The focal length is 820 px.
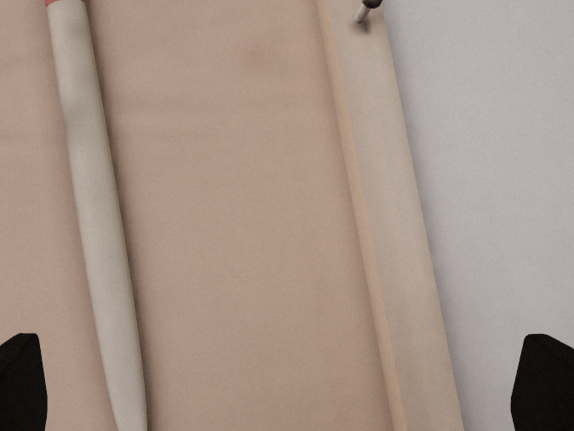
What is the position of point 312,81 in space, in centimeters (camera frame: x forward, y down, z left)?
(31.4, -5.1, -0.9)

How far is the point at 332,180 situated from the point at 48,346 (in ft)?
0.398

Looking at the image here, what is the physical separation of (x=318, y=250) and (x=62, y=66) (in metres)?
0.116

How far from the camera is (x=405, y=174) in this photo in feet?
0.968

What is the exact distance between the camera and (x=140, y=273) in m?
0.297

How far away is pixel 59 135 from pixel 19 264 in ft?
0.164

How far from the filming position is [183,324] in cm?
29.7

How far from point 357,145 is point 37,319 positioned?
131 millimetres

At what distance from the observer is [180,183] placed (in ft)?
0.994

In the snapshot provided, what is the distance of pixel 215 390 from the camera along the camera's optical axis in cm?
29.6

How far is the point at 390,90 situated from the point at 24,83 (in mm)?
135

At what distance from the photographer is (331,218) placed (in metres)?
0.309

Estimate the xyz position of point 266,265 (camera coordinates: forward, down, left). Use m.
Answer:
(0.304, 0.019, 0.008)

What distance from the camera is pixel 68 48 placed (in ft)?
0.957

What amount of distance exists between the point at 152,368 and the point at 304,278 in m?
0.065

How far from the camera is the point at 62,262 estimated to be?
29.4cm

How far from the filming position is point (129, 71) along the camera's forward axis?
0.305 metres

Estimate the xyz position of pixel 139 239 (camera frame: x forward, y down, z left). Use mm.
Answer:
(299, 9, 55)
